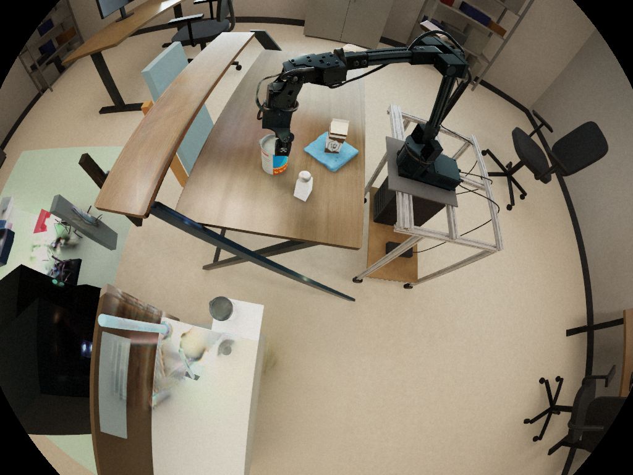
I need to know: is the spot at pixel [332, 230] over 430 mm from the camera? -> Yes
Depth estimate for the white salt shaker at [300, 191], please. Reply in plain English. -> The white salt shaker at [300, 191] sits about 532 mm away.
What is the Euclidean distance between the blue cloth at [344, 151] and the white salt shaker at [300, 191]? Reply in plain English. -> Approximately 188 mm.
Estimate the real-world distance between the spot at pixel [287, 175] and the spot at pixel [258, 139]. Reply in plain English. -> Just about 147 mm.
